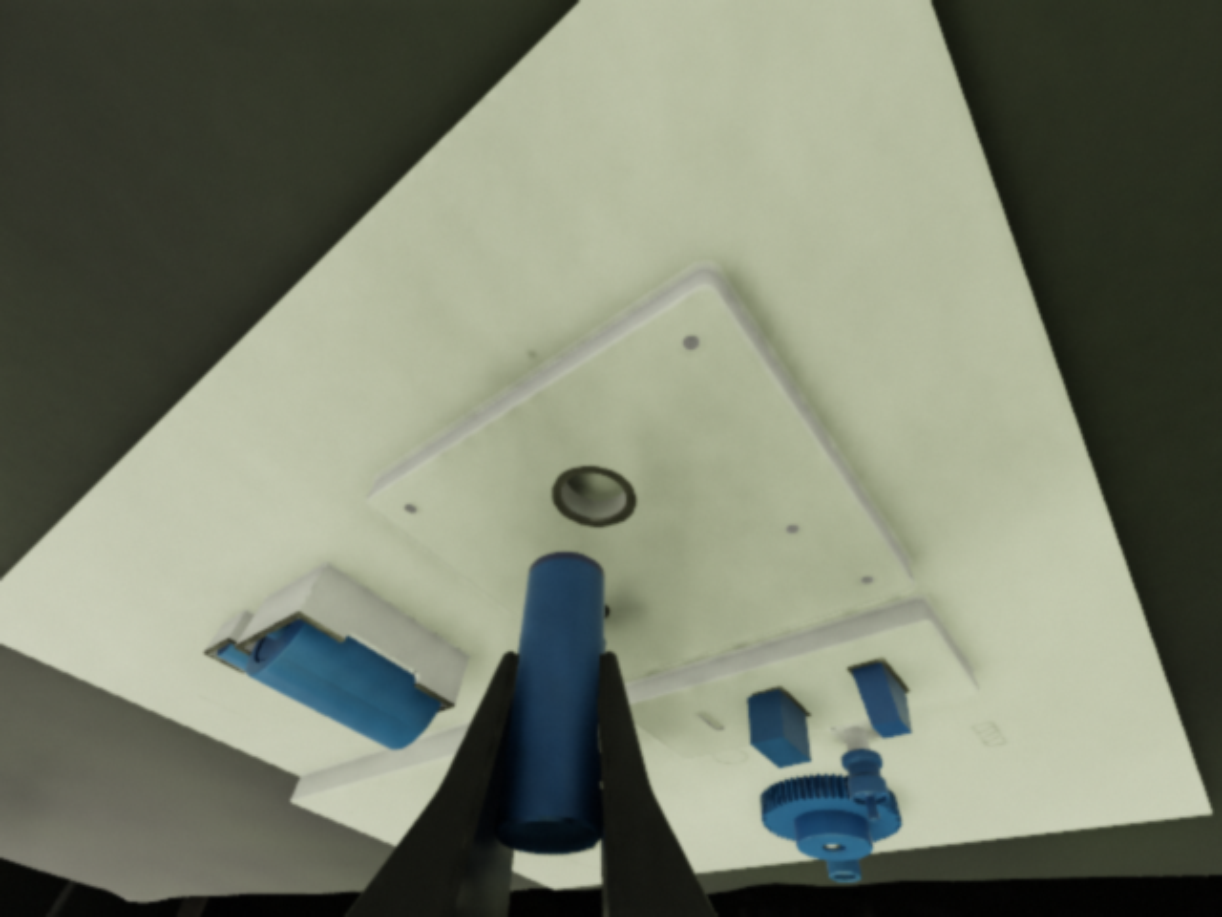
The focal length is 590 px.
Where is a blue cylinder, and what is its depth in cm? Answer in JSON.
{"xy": [550, 816], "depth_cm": 8.4}
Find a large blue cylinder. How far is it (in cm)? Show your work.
Location: (333, 677)
Opposite edges: (326, 716), (364, 644)
Span in pixels = sqrt((364 - 326)^2 + (716 - 644)^2) = 81 px
Real span ≈ 2.6 cm
Distance = focal length * real span / span in pixels = 590 * 2.6 / 81 = 18.9 cm
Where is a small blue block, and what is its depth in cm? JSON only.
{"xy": [877, 696], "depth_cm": 18.5}
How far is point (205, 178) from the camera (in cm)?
12.4
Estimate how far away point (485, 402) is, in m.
0.146
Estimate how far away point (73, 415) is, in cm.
17.2
